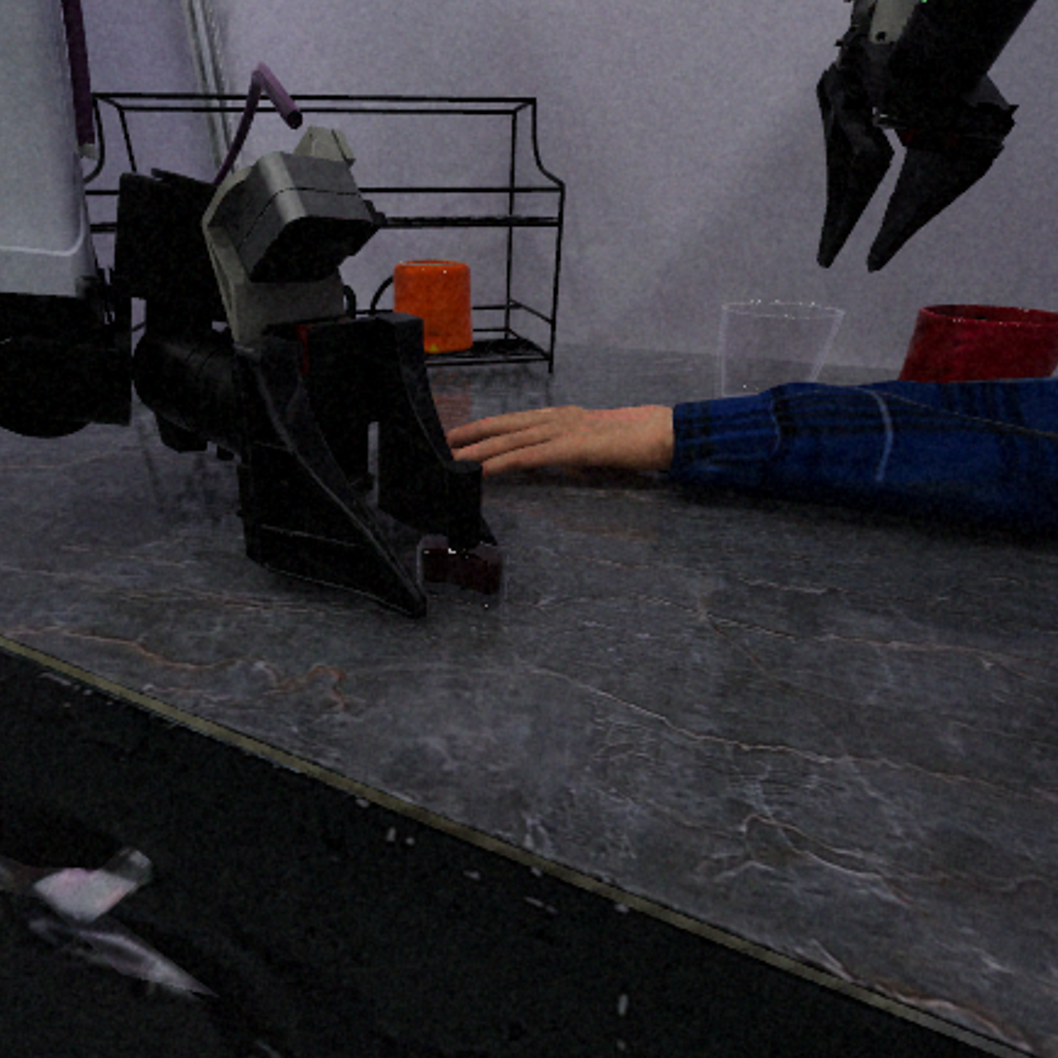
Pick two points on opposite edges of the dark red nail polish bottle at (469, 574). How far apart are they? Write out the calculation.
Actual span ≈ 4.0 cm
Edges: (417, 567), (506, 579)
Span in pixels = √((506 − 417)² + (579 − 567)²) = 90 px
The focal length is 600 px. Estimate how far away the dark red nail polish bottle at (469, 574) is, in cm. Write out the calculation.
Distance = focal length × actual span ÷ span in pixels = 600 × 4.0 ÷ 90 = 26.7 cm
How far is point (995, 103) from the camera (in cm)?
36.6
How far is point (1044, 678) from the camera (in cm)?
22.7
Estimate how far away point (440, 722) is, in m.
0.211
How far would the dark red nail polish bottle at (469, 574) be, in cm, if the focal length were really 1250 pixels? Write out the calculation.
Distance = focal length × actual span ÷ span in pixels = 1250 × 4.0 ÷ 90 = 55.6 cm
